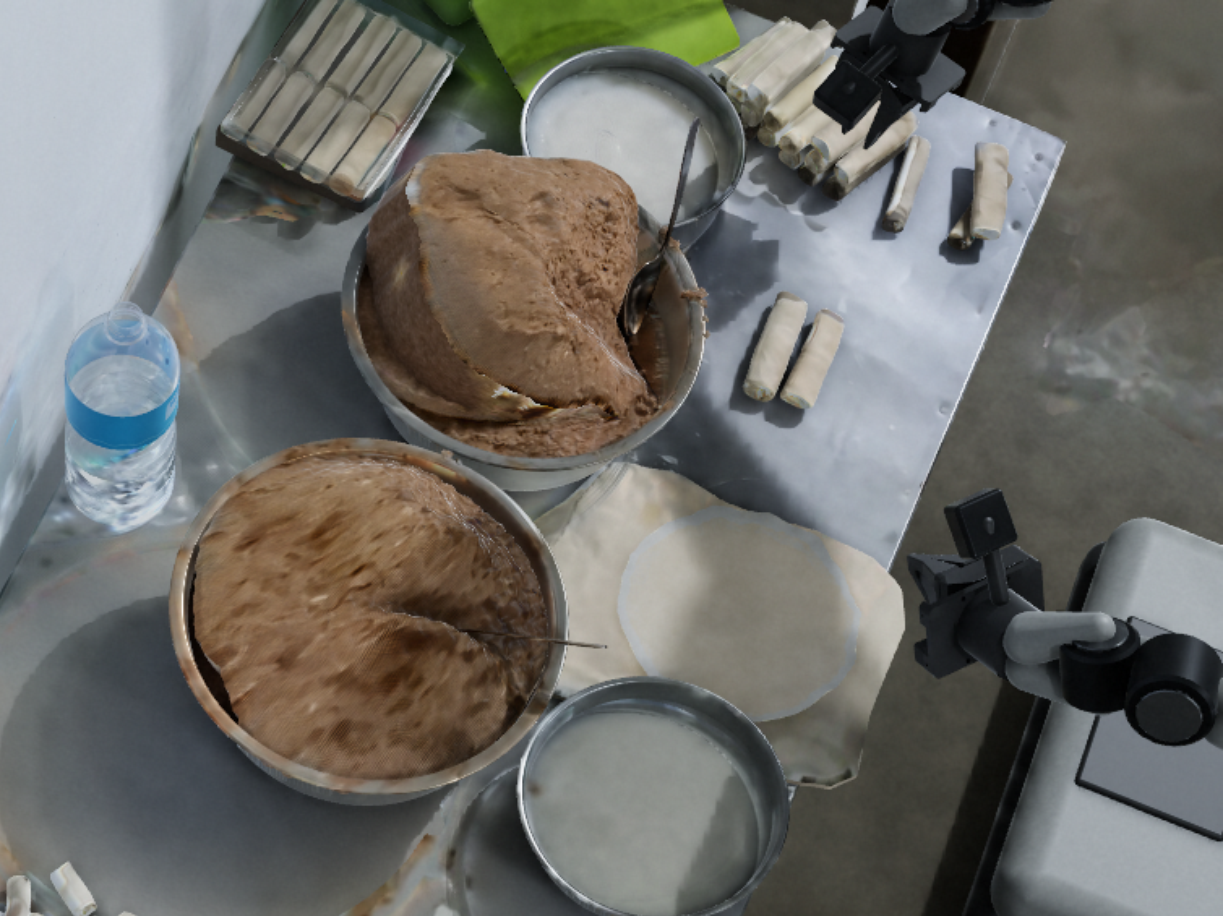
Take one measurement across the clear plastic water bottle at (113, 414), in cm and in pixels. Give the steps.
Physical size ≈ 8.6 cm
Opposite edges: (66, 414), (176, 414)
Size in pixels = 176 - 66 = 110 px
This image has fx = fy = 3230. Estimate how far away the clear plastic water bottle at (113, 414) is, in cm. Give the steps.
Depth = focal length * physical size / size in pixels = 3230 * 8.6 / 110 = 252.5 cm
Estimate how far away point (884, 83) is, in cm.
271.4
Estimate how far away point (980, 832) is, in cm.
328.5
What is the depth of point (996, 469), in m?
3.503
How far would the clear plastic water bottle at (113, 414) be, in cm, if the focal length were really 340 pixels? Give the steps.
Depth = focal length * physical size / size in pixels = 340 * 8.6 / 110 = 26.6 cm
